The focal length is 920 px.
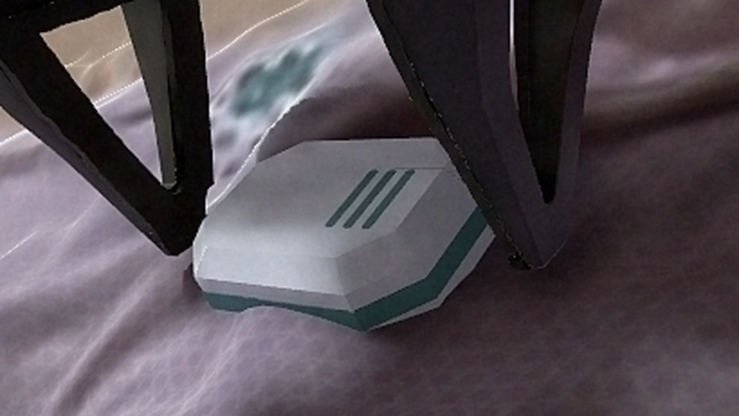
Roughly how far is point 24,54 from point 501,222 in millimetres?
104

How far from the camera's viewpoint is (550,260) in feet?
0.519

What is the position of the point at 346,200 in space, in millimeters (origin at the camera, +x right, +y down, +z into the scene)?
(-4, -1, 177)

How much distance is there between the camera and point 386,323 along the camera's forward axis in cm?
16.5

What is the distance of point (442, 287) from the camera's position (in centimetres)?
16.5

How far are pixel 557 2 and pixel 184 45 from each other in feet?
0.324

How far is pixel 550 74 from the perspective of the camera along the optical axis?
0.155m

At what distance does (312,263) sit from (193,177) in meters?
0.064

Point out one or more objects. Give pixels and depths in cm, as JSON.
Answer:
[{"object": "white case", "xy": [363, 209], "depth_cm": 17.2}]

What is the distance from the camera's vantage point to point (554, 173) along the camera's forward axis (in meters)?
0.156

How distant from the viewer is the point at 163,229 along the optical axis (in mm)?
211

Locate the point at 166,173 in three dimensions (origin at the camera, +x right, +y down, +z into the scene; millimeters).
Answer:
(-49, -8, 219)

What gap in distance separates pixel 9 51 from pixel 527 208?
0.109 metres

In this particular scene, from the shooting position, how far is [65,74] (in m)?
0.193

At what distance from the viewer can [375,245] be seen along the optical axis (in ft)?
0.532
